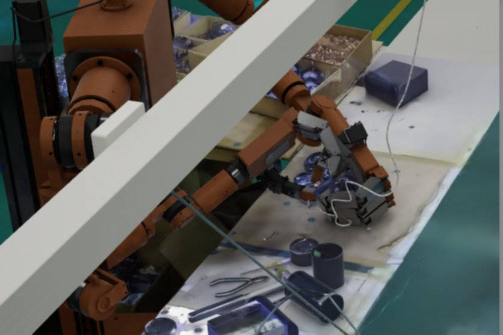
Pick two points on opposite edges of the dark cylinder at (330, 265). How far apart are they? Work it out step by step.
True size ≈ 6.5 cm
Endpoints: (312, 267), (344, 265)
Size in pixels = sqrt((344 - 312)^2 + (267 - 265)^2) = 32 px
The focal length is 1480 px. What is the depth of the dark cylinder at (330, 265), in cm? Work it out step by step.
Depth = focal length * true size / size in pixels = 1480 * 6.5 / 32 = 300.6 cm
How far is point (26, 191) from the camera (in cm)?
318.9
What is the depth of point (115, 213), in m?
1.524
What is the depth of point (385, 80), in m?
3.710
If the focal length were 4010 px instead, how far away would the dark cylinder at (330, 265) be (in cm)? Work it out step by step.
Depth = focal length * true size / size in pixels = 4010 * 6.5 / 32 = 814.5 cm
